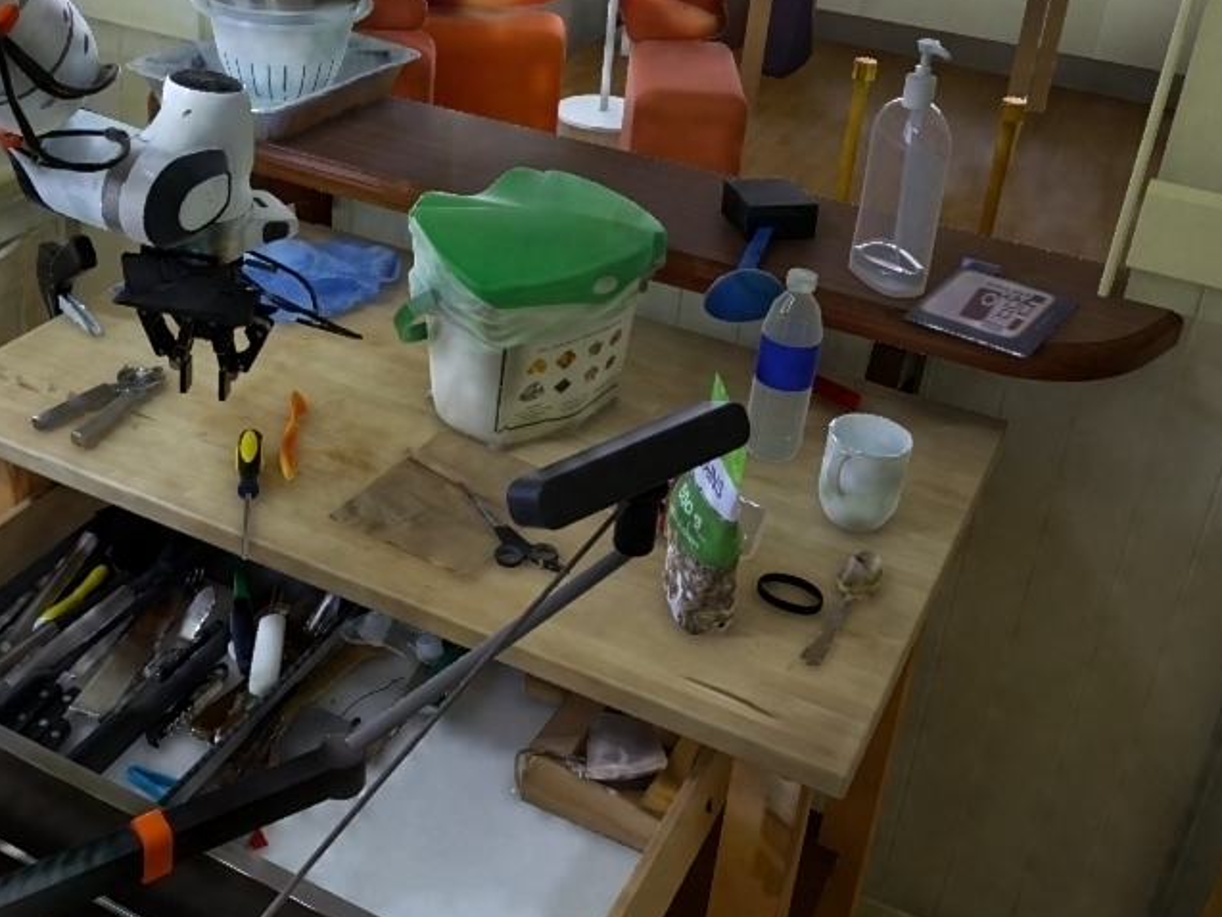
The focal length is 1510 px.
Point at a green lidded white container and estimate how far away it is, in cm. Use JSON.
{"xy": [495, 275], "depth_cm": 151.1}
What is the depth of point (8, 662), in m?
1.521
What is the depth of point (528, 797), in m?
1.425
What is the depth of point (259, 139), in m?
1.948
